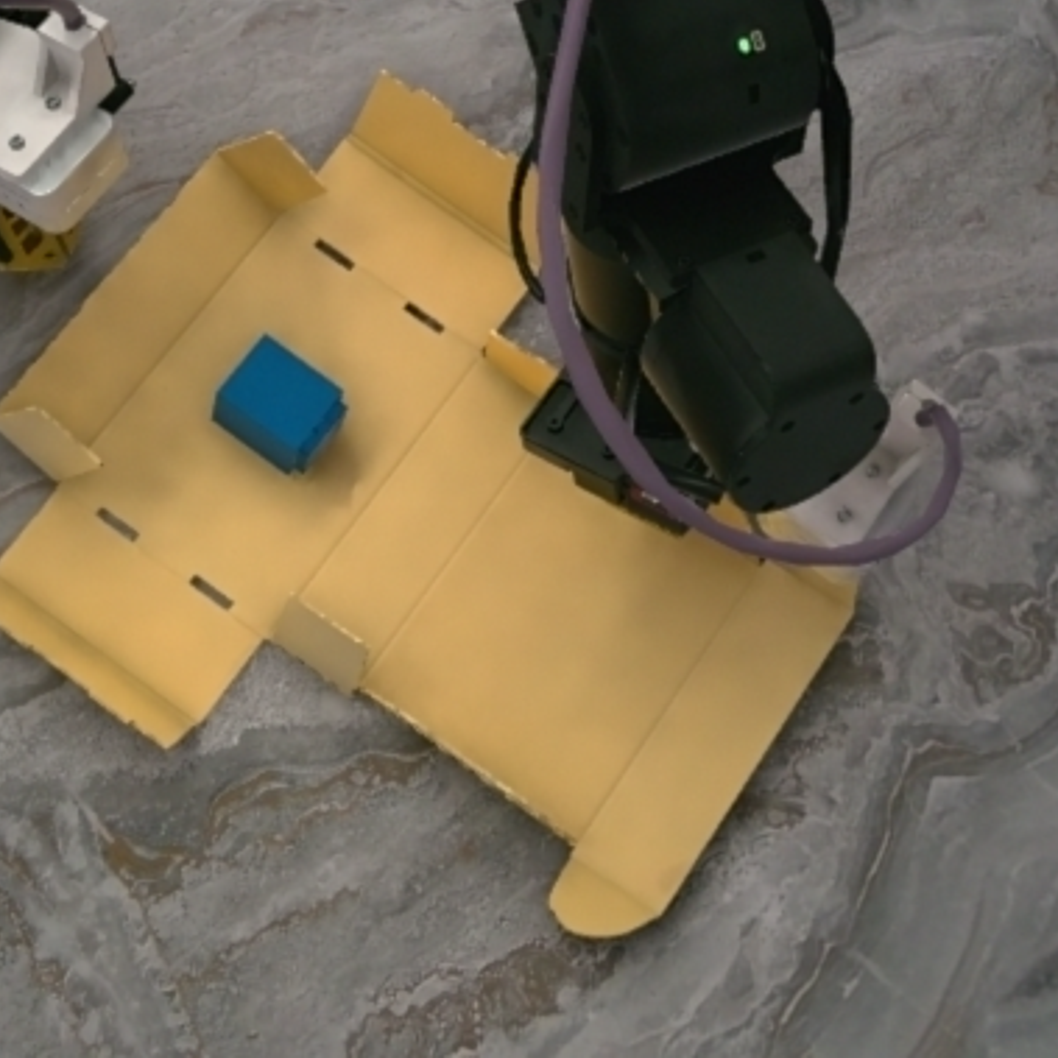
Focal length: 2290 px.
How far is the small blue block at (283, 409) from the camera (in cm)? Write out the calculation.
True size ≈ 4.6 cm
Edges: (232, 371), (328, 443)
Apparent size = √((328 − 232)² + (443 − 371)²) = 120 px
Depth = focal length × true size ÷ apparent size = 2290 × 4.6 ÷ 120 = 87.8 cm
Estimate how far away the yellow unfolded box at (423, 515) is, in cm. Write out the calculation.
True size ≈ 31.6 cm
Edges: (106, 278), (756, 765)
Apparent size = √((756 − 106)² + (765 − 278)²) = 812 px
Depth = focal length × true size ÷ apparent size = 2290 × 31.6 ÷ 812 = 89.1 cm
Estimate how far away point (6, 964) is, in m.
0.820
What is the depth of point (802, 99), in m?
0.684
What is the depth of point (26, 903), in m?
0.828
